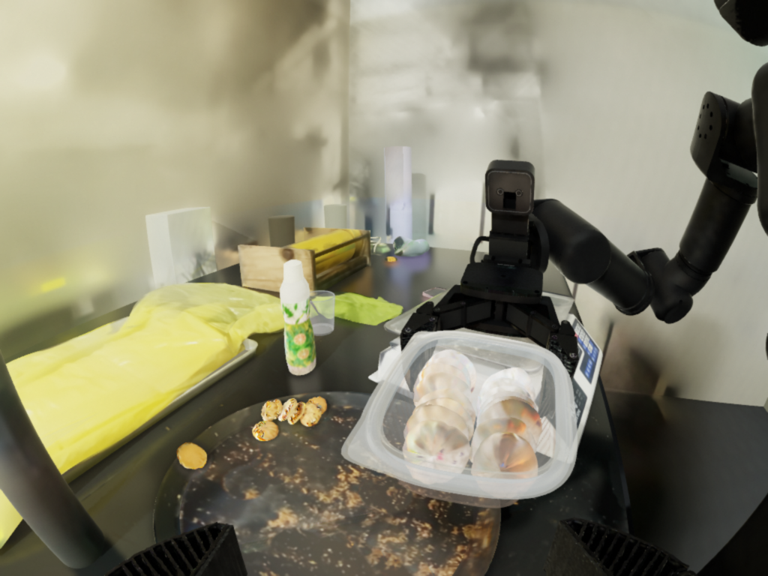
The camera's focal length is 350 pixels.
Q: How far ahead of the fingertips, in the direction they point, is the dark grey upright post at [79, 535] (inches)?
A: 2.8 inches
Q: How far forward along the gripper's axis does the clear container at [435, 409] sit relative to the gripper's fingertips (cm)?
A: 8.1 centimetres
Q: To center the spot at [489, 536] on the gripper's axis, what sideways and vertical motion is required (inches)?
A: right: 4.1 inches, then down: 6.9 inches
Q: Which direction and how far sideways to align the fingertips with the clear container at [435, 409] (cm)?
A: right: 2.5 centimetres
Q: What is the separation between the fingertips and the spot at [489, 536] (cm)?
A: 26.3 centimetres
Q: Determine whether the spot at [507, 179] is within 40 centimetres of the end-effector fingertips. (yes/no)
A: yes
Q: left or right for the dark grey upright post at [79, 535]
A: left
